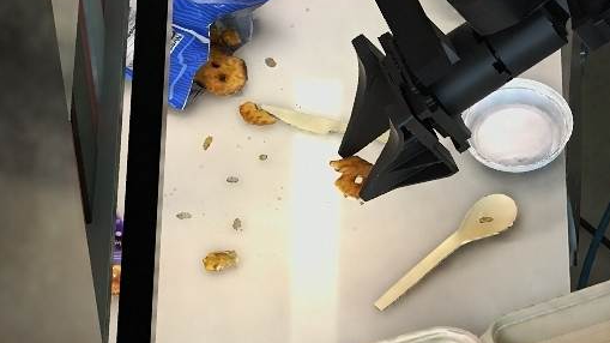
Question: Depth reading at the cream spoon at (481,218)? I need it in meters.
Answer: Roughly 2.75 m.

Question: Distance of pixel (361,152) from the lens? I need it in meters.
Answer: Roughly 2.80 m.

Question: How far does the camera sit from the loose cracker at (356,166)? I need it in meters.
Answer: Roughly 2.68 m.

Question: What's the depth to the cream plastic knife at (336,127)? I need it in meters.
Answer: Roughly 2.82 m.

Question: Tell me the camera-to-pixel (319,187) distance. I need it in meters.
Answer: Roughly 2.78 m.

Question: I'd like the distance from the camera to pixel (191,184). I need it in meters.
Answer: Roughly 2.79 m.

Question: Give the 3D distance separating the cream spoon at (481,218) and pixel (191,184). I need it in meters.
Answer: Roughly 0.24 m.

